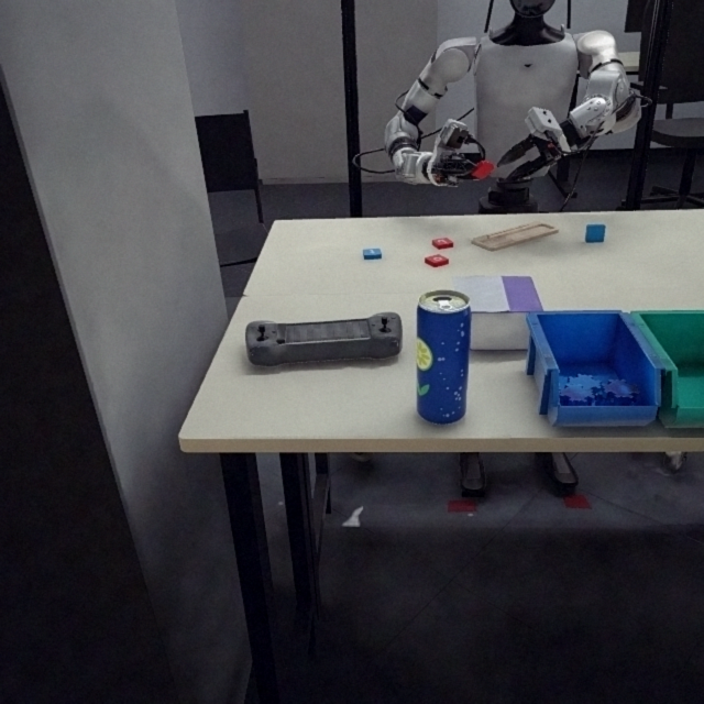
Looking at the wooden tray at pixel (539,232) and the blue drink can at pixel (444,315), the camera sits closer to the blue drink can.
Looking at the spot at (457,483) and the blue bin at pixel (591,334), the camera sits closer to the blue bin at pixel (591,334).
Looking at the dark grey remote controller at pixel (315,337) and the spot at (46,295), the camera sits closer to the spot at (46,295).
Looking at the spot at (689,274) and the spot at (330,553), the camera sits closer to the spot at (689,274).
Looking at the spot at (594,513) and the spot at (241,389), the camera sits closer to the spot at (241,389).
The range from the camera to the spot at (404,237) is 1348 millimetres.
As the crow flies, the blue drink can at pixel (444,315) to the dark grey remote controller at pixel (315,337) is 249 millimetres.
